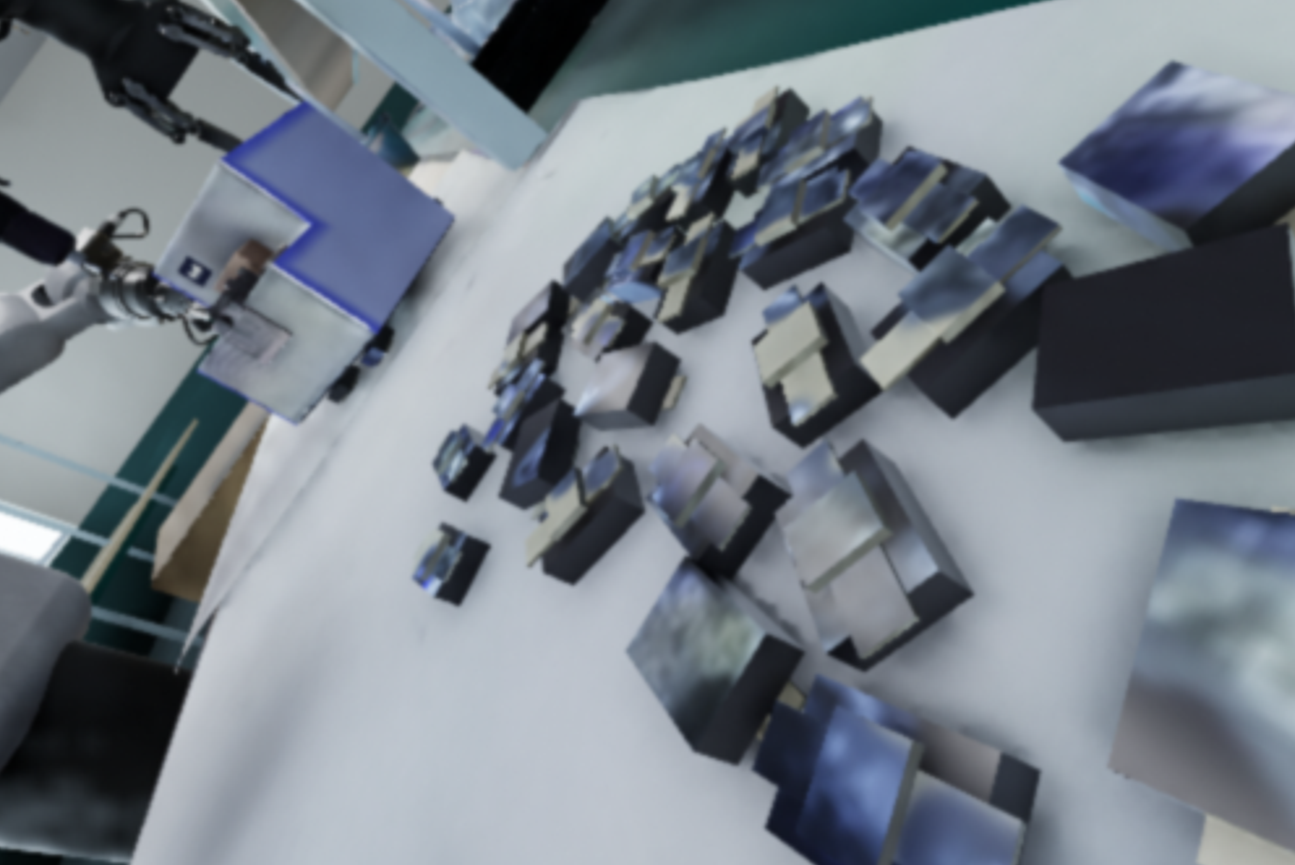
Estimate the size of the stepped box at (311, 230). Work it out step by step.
Real size ≈ 21.0 cm
Endpoints: (202, 373), (372, 151)
Size in pixels = √((372 - 202)² + (373 - 151)²) = 280 px
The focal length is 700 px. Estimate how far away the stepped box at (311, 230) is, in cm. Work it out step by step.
Distance from the camera = focal length · real size / size in pixels = 700 · 21.0 / 280 = 52.5 cm
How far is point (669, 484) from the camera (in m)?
0.132
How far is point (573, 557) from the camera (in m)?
0.158
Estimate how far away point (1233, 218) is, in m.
0.083
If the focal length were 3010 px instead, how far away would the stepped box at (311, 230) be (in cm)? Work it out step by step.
Distance from the camera = focal length · real size / size in pixels = 3010 · 21.0 / 280 = 225.8 cm
